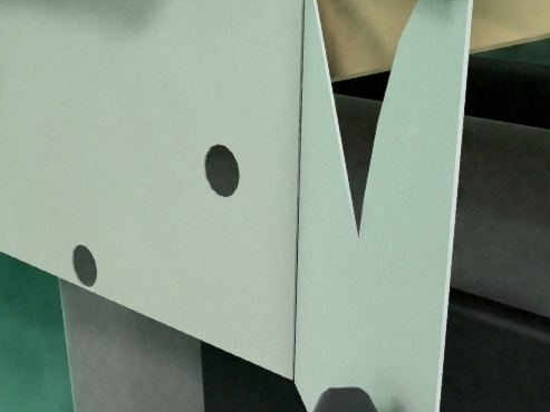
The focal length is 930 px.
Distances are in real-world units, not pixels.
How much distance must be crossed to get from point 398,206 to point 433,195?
1.1 centimetres

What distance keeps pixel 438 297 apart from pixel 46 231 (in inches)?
5.45

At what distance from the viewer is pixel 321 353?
0.135m

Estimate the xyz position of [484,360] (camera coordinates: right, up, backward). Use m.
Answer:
(0.060, -0.044, -0.261)

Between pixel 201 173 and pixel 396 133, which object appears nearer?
pixel 396 133

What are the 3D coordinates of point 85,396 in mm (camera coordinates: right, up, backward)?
(-92, -93, -454)

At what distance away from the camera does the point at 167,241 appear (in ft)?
0.577

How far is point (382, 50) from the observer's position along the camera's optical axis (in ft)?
0.445

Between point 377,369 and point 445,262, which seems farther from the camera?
point 377,369

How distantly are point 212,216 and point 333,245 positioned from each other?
44 mm

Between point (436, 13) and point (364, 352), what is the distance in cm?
4.5

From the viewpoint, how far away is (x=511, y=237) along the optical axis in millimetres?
260

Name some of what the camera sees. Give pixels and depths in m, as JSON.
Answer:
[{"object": "pale grey cardboard box", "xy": [220, 60], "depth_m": 0.157}]

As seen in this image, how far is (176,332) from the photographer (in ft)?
1.257

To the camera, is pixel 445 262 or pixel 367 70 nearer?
pixel 445 262

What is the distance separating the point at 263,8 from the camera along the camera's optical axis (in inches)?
5.80

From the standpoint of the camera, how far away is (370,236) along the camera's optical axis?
107 mm

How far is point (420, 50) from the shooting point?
0.290 ft
